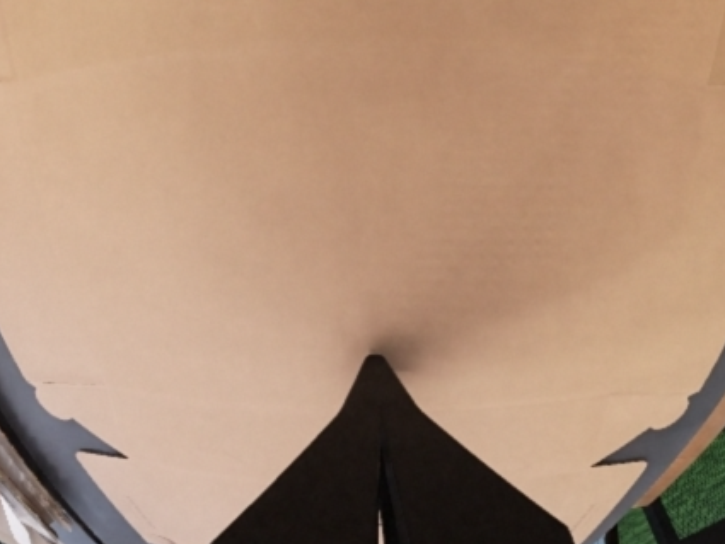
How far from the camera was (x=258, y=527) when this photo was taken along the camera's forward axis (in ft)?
0.144

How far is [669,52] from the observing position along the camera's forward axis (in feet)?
0.222

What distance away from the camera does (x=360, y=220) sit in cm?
9.1

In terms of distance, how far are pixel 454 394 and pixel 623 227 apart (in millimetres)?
67

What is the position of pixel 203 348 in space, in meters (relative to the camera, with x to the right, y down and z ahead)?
(-0.045, 0.023, 0.113)

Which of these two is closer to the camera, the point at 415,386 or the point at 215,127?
the point at 215,127

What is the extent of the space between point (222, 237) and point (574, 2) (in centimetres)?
9.4

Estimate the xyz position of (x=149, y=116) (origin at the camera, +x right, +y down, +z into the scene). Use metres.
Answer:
(-0.048, -0.033, 0.079)

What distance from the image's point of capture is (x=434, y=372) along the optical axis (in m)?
0.115

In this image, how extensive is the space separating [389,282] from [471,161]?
0.034m

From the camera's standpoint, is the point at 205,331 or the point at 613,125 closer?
the point at 613,125

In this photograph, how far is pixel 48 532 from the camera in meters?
0.170

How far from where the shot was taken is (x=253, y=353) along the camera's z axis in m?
0.113

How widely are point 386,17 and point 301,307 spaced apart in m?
0.070

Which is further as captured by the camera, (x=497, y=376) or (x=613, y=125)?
(x=497, y=376)

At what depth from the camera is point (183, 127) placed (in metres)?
0.081

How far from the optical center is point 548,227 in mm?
91
